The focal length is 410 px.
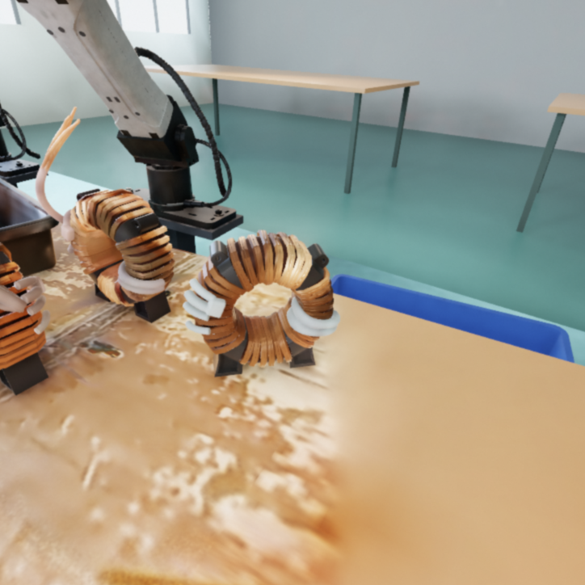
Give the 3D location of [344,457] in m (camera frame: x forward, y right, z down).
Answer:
(0.280, 0.036, 0.113)

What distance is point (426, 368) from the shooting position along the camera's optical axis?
0.362 metres

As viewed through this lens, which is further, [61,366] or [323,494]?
[61,366]

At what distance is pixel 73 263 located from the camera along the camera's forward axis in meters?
0.499

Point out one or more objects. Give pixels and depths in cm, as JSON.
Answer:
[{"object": "toroid", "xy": [131, 243], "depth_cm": 34.9}]

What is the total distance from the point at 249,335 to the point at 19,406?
178 mm

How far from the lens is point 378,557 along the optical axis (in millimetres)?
226

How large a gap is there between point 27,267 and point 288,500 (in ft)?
1.303

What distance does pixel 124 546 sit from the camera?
22.4cm

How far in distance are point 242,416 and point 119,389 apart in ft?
0.338

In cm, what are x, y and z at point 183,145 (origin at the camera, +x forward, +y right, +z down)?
(55.1, -14.6, -19.8)

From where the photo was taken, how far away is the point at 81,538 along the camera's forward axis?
0.745 feet

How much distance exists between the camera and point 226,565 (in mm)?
219

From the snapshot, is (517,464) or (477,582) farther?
(517,464)

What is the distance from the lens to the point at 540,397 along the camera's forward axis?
33.7cm

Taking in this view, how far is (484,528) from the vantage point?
242 millimetres

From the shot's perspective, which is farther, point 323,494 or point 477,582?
point 323,494

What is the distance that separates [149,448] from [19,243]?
1.000 ft
